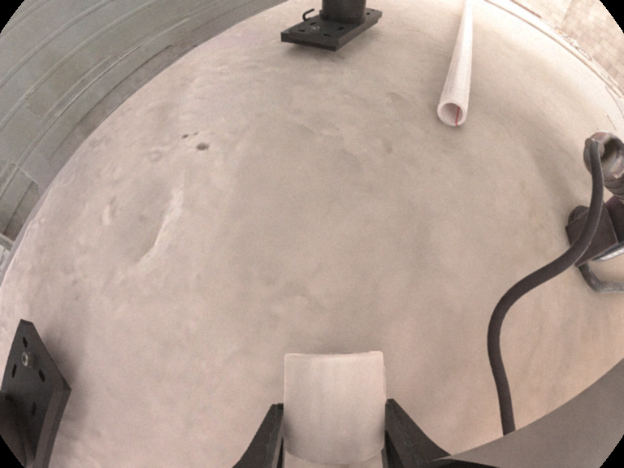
### Is it the long white pipe at (452, 101) or the white pipe fitting at (340, 416) that's farther from the camera?
[1] the white pipe fitting
[2] the long white pipe
[2]

### Okay, the surface at (260, 349) versus the surface at (346, 452): which one's closer to the camera?
[1] the surface at (260, 349)
[2] the surface at (346, 452)
[2]

### Is it more than 10 in from the camera to the surface at (289, 348)?
[1] Yes
[2] No
[2]

### Between the surface at (331, 286) and the surface at (451, 100), how much farther out is the latter?
[1] 6.5 in
[2] 1.7 in
[3] 3.3 in
[4] 12.5 in
[2]

### What's the depth to the surface at (491, 123)?
[1] 4.4 in
[2] 40.1 in
[3] 9.2 in
[4] 19.2 in
[3]

